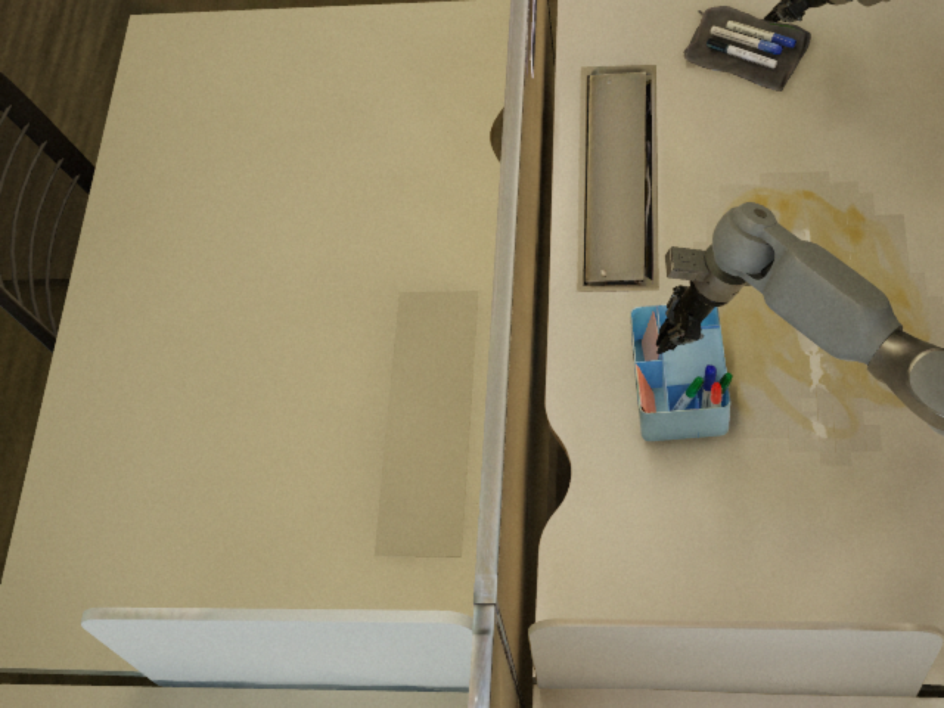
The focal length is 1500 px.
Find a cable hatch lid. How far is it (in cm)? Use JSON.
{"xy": [623, 251], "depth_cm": 260.9}
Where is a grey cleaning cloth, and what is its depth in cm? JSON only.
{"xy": [786, 62], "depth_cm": 277.2}
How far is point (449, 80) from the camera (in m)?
2.873
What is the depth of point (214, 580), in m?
2.401
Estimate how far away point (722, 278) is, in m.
2.137
